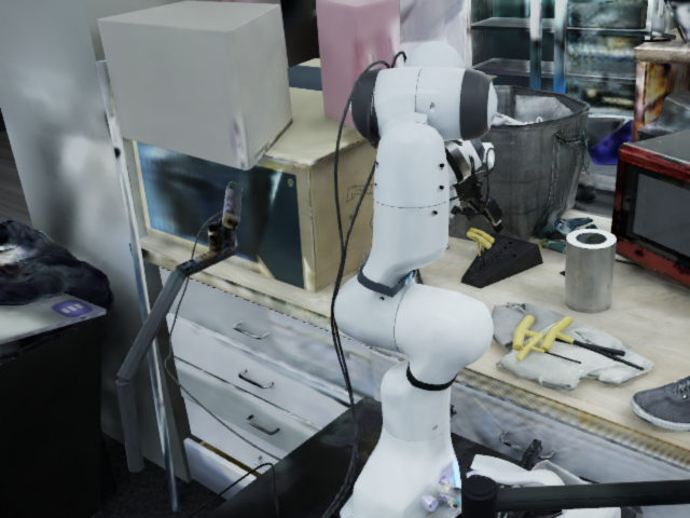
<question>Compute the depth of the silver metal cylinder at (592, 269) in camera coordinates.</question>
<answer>1.66 meters</answer>
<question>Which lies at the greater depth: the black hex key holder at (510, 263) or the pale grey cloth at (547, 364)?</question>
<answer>The black hex key holder</answer>
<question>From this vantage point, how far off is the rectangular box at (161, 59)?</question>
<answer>1.81 meters</answer>
